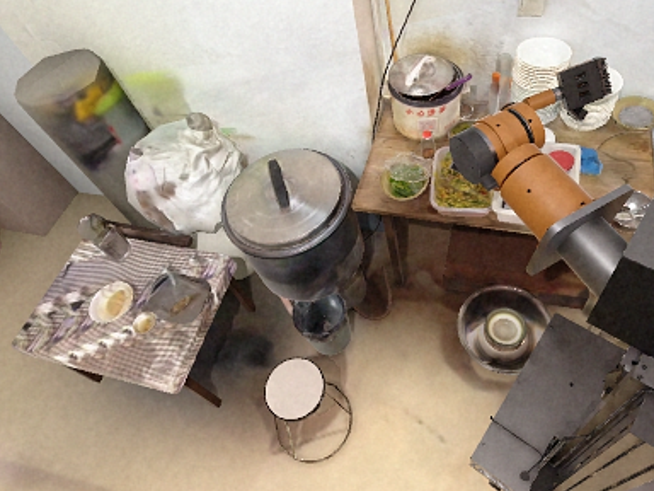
> Check which of the cream rice cooker located at x=423, y=115 and the bowl located at x=513, y=317 is farther from the camera.
the bowl
> Check which of the spot at x=380, y=280 and the round metal lid located at x=268, y=186 is farther from the camera.
the spot at x=380, y=280
> Check which of the spot at x=373, y=306 and the spot at x=288, y=244 is farther from the camera.
the spot at x=373, y=306
> Check which of the spot at x=498, y=300 and the round stool located at x=295, y=382 is farther from the camera.
the spot at x=498, y=300
> Check which of the spot at x=443, y=169 and the spot at x=559, y=311 is farther from the camera.
the spot at x=559, y=311
> Does the spot at x=309, y=23 sit beyond the 1.1 metres mark from the camera? Return a boolean.
true
> Say how far the spot at x=373, y=306 is from the cream rice cooker located at x=423, y=115. In metres, please.
0.99 metres
